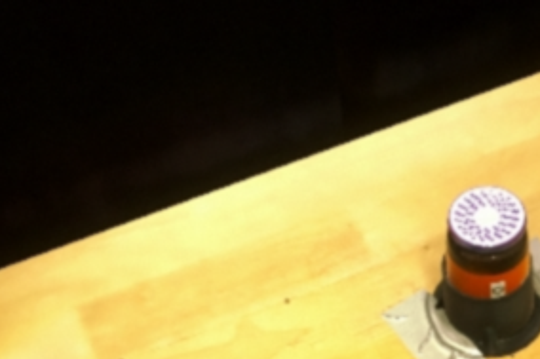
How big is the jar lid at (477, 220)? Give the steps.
Physical size ≈ 6.7 cm
Edge pixels: (446, 220), (526, 220)
Size in the image = 526 − 446 = 80 px
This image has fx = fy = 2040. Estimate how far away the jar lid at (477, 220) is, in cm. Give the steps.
Depth = focal length × physical size / size in the image = 2040 × 6.7 / 80 = 170.8 cm
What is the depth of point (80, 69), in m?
2.098
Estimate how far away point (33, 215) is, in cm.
225.6
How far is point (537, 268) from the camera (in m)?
1.853
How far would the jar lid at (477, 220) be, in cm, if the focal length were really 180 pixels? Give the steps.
Depth = focal length × physical size / size in the image = 180 × 6.7 / 80 = 15.1 cm
